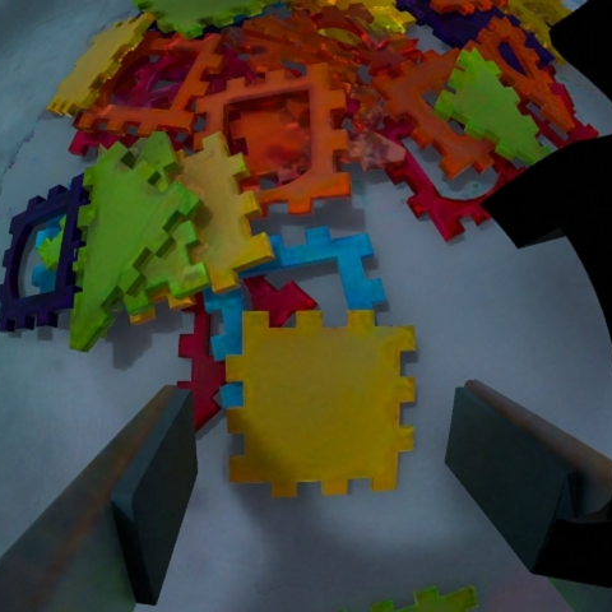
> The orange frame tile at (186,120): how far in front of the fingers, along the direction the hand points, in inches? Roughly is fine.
approx. 2 in
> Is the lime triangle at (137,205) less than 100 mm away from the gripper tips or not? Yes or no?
yes
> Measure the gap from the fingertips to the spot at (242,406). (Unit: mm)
approx. 28 mm
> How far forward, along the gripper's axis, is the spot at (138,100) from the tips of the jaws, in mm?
approx. 58 mm
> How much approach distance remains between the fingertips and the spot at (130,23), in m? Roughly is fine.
approx. 0.06 m
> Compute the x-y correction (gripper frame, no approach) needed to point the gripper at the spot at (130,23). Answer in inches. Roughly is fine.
left 3 in / up 5 in
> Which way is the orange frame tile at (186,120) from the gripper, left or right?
left
